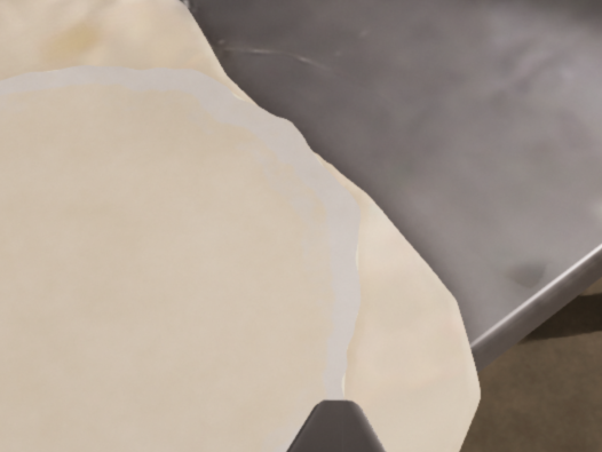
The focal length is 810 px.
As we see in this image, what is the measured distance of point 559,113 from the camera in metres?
0.325

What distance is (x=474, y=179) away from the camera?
311 millimetres

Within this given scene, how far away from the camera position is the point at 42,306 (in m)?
0.279

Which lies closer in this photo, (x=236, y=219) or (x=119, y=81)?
(x=236, y=219)

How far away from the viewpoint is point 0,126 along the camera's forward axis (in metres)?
0.320

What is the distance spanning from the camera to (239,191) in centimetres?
30.0

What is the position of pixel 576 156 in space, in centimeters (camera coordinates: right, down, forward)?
(10.8, -2.7, 31.4)

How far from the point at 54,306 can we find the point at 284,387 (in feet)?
0.277

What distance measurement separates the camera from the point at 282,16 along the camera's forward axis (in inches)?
14.12

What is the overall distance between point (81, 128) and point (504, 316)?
17.4 centimetres

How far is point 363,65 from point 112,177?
114mm

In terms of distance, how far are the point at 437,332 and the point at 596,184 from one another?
3.67 inches

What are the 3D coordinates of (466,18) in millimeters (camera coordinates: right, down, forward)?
(72, -89, 353)

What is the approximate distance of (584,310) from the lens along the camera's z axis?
37.76 inches

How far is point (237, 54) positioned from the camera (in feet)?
1.144

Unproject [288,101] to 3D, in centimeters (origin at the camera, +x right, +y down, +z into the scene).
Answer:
(-0.5, -5.0, 33.4)

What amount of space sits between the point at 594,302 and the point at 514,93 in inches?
27.69

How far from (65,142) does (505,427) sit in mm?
707

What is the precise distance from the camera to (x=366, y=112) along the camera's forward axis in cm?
33.0
